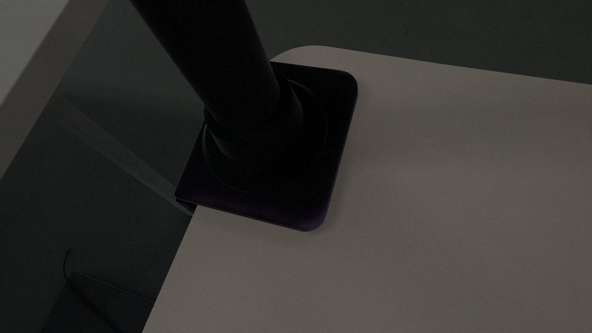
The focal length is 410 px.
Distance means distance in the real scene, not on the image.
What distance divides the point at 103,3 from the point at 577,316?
1.038ft

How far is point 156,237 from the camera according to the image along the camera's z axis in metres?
1.017

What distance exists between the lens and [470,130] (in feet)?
0.559

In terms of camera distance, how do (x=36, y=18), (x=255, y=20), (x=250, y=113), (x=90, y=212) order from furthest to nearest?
(x=255, y=20)
(x=90, y=212)
(x=36, y=18)
(x=250, y=113)

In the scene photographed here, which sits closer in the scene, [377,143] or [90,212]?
[377,143]

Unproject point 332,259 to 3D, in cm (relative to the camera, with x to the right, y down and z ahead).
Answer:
(1.4, 3.6, 16.0)

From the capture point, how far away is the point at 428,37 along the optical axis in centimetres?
110.3

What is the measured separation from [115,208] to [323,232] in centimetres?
103.3

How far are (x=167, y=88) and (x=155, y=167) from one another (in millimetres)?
255

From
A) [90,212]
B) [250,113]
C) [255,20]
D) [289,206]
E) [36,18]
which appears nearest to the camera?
[250,113]

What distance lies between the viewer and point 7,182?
1.182 meters

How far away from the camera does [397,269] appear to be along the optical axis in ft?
0.504

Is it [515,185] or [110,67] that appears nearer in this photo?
[515,185]

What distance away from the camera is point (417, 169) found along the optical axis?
0.552ft

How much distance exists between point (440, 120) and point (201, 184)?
0.106 metres

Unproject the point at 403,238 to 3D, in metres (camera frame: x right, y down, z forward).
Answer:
(0.041, 0.028, 0.158)

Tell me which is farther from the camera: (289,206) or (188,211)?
(188,211)

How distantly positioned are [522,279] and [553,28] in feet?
3.714

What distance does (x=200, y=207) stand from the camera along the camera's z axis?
181 millimetres

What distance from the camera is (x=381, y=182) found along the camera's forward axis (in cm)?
16.9

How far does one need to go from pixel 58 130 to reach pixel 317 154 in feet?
4.205

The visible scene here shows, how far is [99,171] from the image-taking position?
3.724 ft

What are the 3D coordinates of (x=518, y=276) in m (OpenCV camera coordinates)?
(0.078, 0.039, 0.145)
